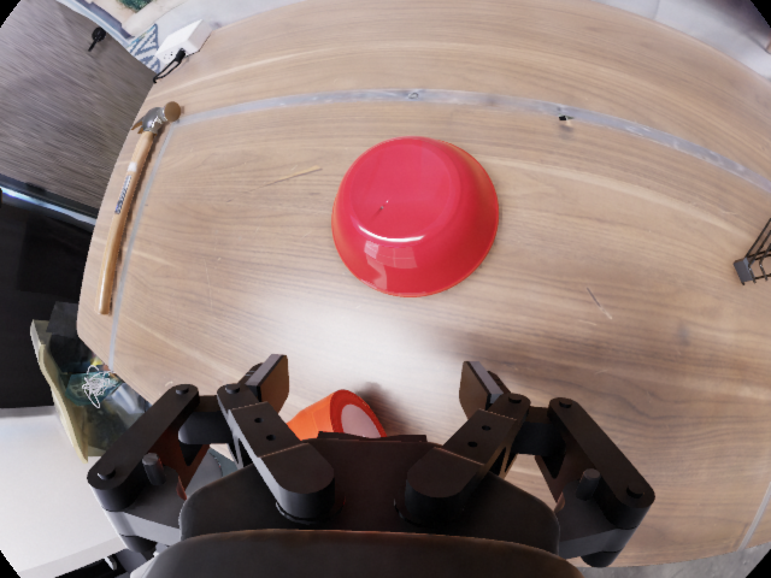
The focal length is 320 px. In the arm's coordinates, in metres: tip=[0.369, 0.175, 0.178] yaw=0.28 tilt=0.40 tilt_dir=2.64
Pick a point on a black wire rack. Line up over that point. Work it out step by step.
Black wire rack: pixel (742, 273)
Going straight down, the gripper lands at: (420, 353)
Error right in the image ≈ 0.355 m
Error up in the image ≈ 0.073 m
Image right, in the arm's axes = (cos(yaw), sin(yaw)) = (cos(0.28), sin(0.28)) = (0.961, 0.276)
Image up, in the arm's axes = (-sin(yaw), cos(yaw)) = (-0.276, 0.961)
Move = error right × image right + error up × image up = 0.355 × (0.961, 0.276) + 0.073 × (-0.276, 0.961) = (0.321, 0.168) m
New position = tip + move = (0.369, 0.175) + (0.321, 0.168) = (0.690, 0.343) m
Length of the move = √(0.321² + 0.168²) = 0.362 m
Already lined up (within 0.02 m)? 0.362 ≥ 0.02, so no
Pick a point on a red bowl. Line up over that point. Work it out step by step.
Red bowl: pixel (399, 188)
Going straight down, the gripper lands at: (420, 353)
Error right in the image ≈ -0.010 m
Error up in the image ≈ 0.132 m
Image right, in the arm's axes = (cos(yaw), sin(yaw)) = (cos(0.28), sin(0.28)) = (0.961, 0.276)
Image up, in the arm's axes = (-sin(yaw), cos(yaw)) = (-0.276, 0.961)
Move = error right × image right + error up × image up = -0.010 × (0.961, 0.276) + 0.132 × (-0.276, 0.961) = (-0.046, 0.124) m
New position = tip + move = (0.369, 0.175) + (-0.046, 0.124) = (0.323, 0.299) m
Length of the move = √((-0.046)² + 0.124²) = 0.132 m
Already lined up (within 0.02 m)? 0.132 ≥ 0.02, so no
